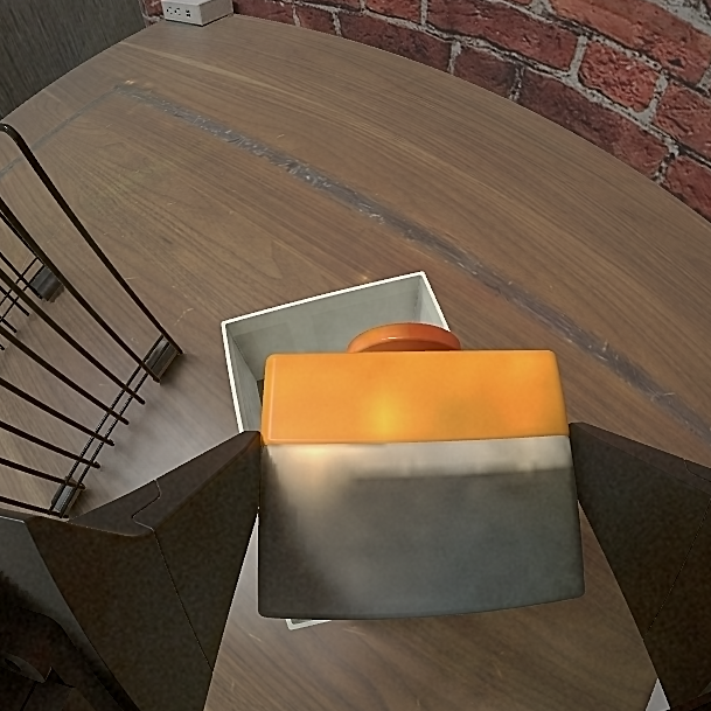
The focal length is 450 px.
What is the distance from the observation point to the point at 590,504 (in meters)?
0.09

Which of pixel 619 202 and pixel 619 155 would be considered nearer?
pixel 619 202

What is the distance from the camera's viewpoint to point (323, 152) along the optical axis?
407 millimetres

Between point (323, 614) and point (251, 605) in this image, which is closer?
point (323, 614)

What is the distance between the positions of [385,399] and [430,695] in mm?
216

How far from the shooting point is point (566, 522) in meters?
0.09

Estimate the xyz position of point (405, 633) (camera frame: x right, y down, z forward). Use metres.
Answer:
(0.028, 0.162, 0.224)

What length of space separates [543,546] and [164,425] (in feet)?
0.86

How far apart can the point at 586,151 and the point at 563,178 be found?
0.07 meters

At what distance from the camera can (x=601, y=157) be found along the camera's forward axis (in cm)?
41.1

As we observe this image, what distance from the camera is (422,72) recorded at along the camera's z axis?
19.05 inches

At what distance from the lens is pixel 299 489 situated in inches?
3.82

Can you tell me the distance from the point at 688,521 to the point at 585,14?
0.49m

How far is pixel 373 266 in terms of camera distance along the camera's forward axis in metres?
0.34

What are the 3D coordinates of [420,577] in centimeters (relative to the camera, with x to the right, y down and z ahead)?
(1.4, 4.8, 8.8)

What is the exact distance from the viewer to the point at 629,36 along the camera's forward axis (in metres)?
0.30

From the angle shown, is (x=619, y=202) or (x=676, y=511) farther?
(x=619, y=202)
